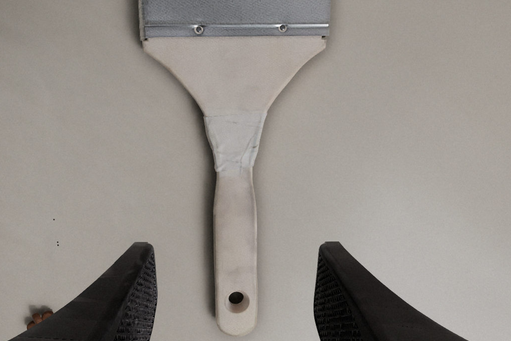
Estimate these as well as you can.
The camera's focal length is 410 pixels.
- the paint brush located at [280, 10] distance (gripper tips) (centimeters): 14
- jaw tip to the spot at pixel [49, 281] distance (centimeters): 15
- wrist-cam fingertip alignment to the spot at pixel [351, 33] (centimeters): right 6, up 6
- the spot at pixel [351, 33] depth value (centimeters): 21
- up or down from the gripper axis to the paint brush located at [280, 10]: up
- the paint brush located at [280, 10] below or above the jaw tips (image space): above
